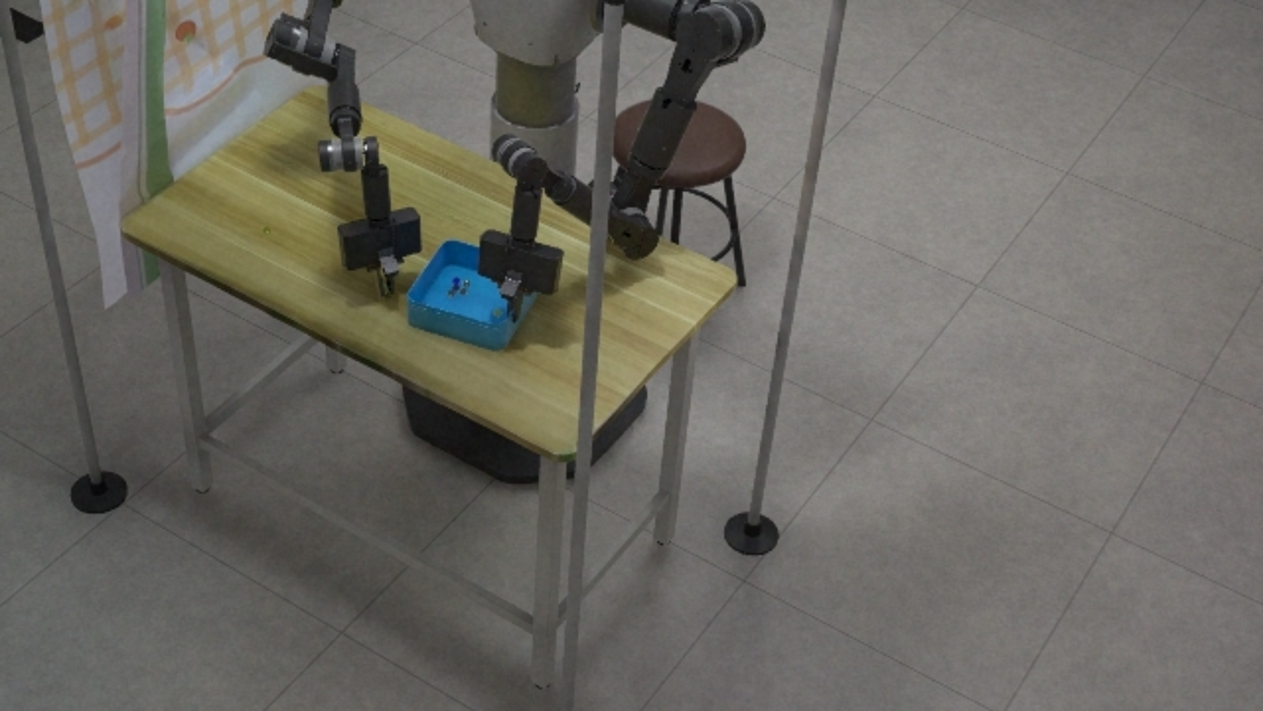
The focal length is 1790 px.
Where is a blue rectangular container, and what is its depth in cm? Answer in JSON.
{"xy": [421, 311], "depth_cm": 319.5}
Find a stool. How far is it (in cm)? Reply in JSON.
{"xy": [707, 145], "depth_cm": 416.3}
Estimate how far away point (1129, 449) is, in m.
4.18
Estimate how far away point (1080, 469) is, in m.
4.12
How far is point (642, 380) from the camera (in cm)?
316.9
